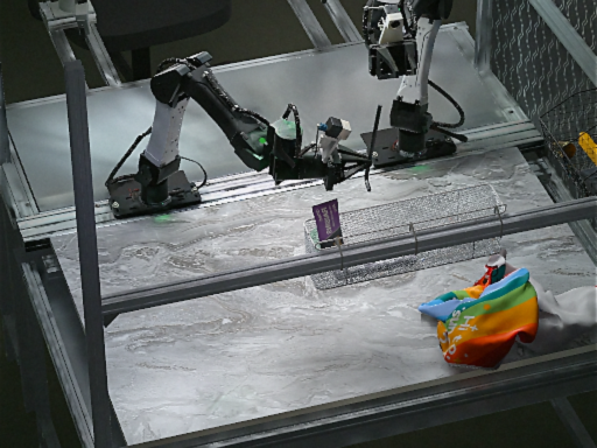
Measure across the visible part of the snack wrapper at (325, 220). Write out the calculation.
Physical size ≈ 4.6 cm
Edge pixels: (316, 222), (339, 217)
Size in the image = sqrt((339 - 316)^2 + (222 - 217)^2) = 24 px
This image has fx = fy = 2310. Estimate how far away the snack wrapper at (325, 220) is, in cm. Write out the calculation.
Distance = focal length * physical size / size in the image = 2310 * 4.6 / 24 = 442.8 cm
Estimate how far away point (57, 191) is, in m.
5.187
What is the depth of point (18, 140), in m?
5.344
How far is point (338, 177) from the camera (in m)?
4.762
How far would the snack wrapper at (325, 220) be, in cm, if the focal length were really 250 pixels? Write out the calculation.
Distance = focal length * physical size / size in the image = 250 * 4.6 / 24 = 47.9 cm
